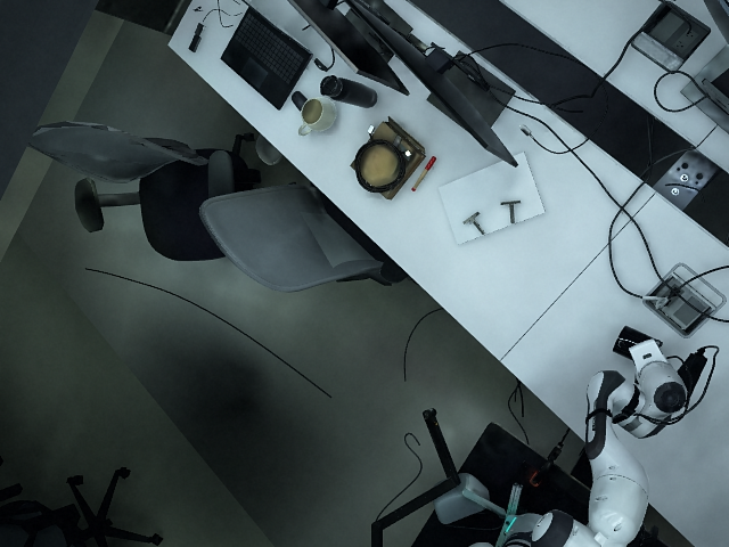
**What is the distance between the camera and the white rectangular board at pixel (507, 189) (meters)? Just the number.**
2.10

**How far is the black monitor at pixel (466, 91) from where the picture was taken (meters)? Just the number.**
2.14

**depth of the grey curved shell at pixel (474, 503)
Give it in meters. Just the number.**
1.95

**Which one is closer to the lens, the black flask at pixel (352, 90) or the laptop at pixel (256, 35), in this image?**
black flask

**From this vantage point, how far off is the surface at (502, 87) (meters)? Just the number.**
2.08

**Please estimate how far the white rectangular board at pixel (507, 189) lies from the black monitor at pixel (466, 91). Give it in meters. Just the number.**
0.34

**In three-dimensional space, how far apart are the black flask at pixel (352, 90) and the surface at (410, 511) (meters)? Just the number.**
1.29

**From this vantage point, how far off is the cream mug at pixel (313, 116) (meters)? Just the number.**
2.30

